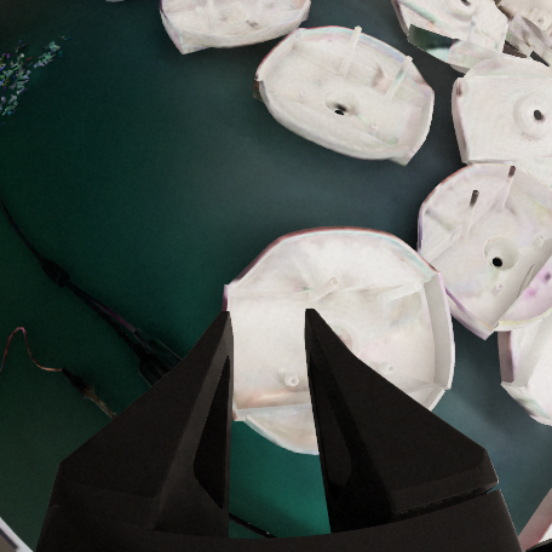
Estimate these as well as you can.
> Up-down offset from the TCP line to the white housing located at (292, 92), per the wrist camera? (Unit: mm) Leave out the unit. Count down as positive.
-60
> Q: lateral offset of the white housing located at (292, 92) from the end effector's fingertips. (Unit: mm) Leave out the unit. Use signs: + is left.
-19
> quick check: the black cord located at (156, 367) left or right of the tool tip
left
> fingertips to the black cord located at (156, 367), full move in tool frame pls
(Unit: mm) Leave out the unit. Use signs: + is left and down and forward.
[56, 45, 14]
